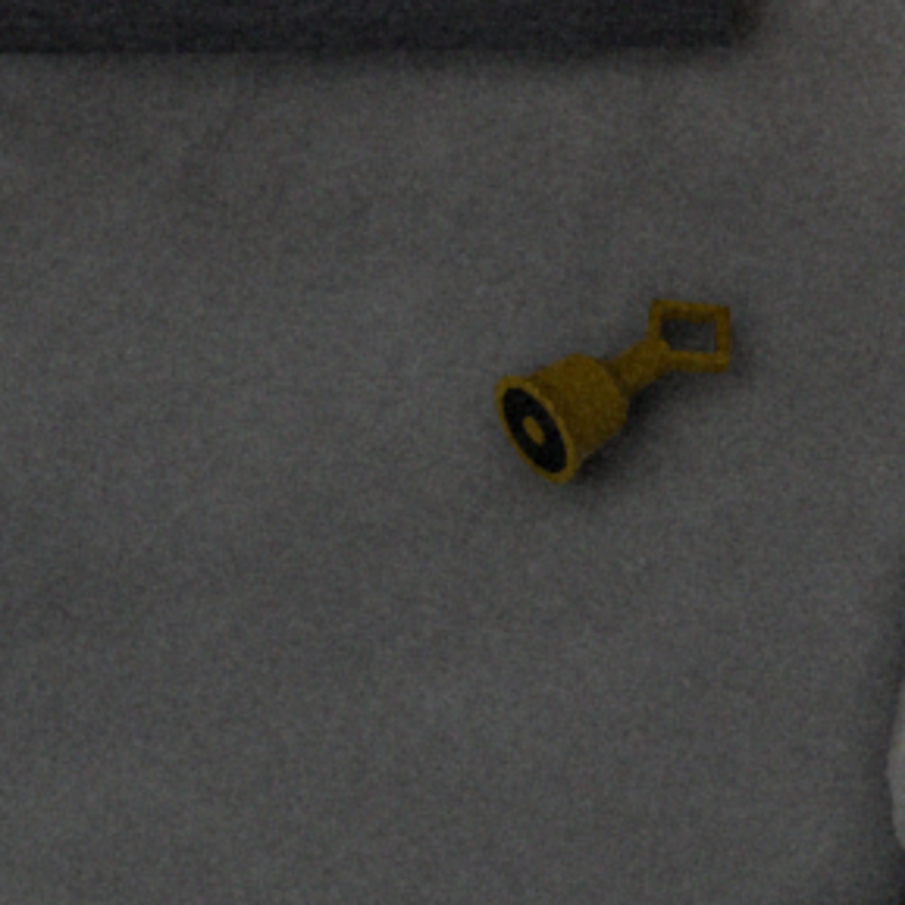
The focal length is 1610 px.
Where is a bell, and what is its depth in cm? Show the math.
Location: (574, 396)
Edges: (510, 442), (729, 326)
Span in pixels = sqrt((729 - 510)^2 + (442 - 326)^2) = 248 px
Physical span: about 6.0 cm
Depth = focal length * physical span / span in pixels = 1610 * 6.0 / 248 = 39.0 cm
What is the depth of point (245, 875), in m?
0.330
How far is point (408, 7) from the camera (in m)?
0.458
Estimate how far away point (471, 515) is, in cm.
37.2
